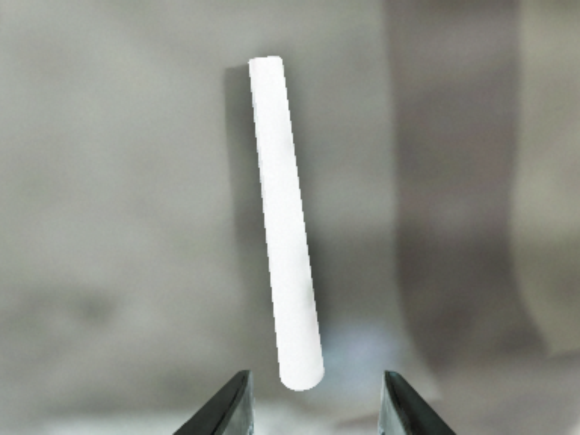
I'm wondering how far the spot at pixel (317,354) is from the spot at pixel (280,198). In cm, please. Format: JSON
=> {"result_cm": 8.6}
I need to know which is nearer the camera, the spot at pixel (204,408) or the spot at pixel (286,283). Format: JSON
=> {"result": "spot at pixel (204,408)"}
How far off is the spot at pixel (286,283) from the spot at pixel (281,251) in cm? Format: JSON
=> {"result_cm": 1.6}
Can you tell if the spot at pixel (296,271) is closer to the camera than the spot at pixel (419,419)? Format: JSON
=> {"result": false}
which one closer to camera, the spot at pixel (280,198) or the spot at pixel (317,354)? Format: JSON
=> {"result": "spot at pixel (280,198)"}
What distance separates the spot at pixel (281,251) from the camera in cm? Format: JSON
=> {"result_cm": 16.6}
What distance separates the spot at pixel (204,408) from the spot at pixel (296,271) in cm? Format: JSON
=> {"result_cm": 9.8}
